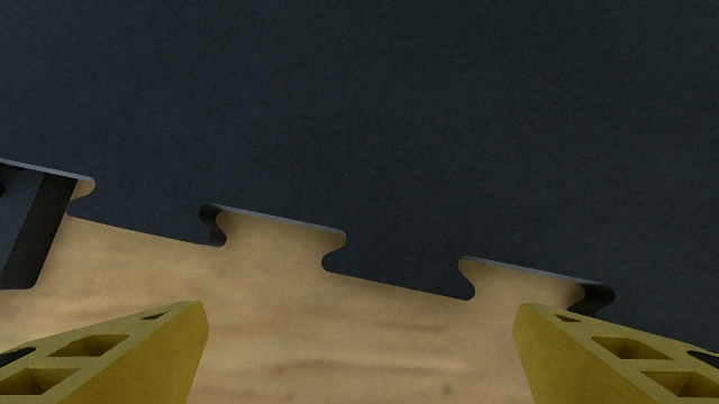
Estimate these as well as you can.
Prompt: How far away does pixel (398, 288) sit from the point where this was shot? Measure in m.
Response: 0.150 meters.

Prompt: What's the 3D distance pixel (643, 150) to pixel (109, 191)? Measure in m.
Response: 0.255 meters.

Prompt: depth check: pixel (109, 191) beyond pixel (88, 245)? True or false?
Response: False.

